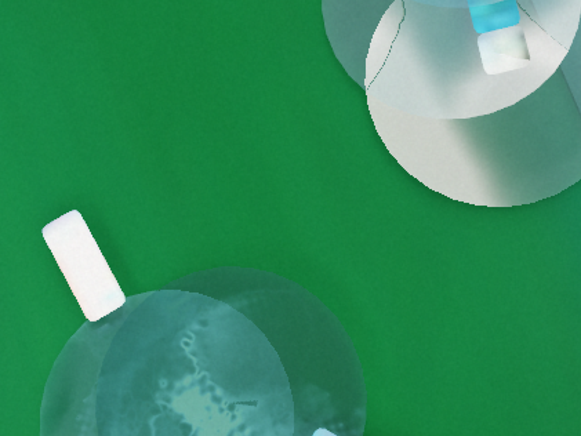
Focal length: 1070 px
the peeled film at (x=286, y=409) depth = 17.2 cm
the clear plastic disc at (x=576, y=112) z distance from camera = 17.4 cm
the spot at pixel (x=100, y=48) z-depth = 18.8 cm
camera range to the spot at pixel (x=411, y=415) = 17.3 cm
lens-to-spot at pixel (x=185, y=228) distance = 18.2 cm
sensor-to-spot at pixel (x=549, y=290) distance = 17.4 cm
depth to the spot at pixel (x=25, y=62) = 18.9 cm
